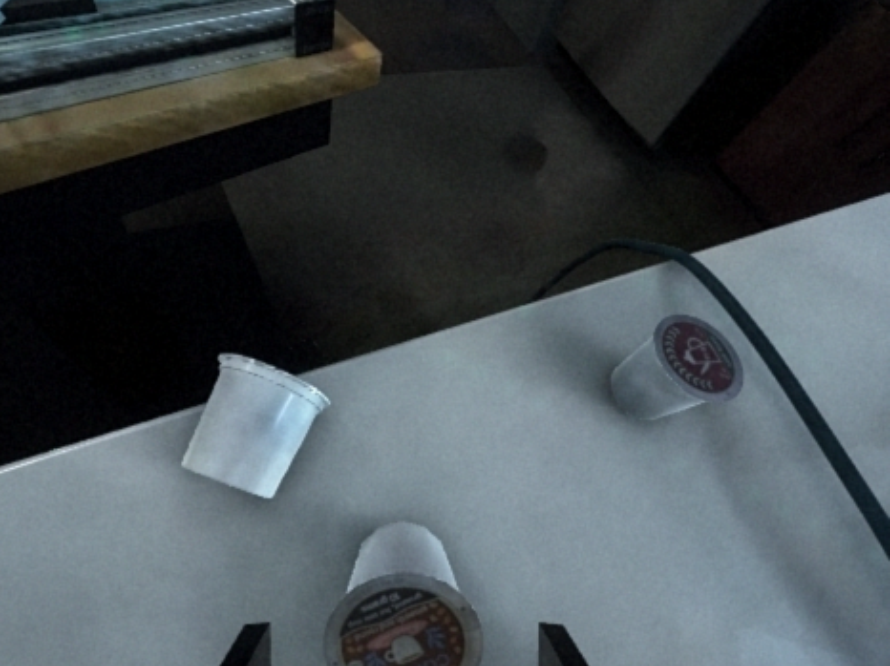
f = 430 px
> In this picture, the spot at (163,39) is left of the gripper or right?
left
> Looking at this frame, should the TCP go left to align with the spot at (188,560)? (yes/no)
yes
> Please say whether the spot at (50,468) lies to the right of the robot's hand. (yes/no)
no
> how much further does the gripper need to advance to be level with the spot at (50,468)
4.8 centimetres
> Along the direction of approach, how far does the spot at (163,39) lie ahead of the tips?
17.2 centimetres
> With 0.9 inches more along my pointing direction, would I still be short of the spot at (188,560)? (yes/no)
yes
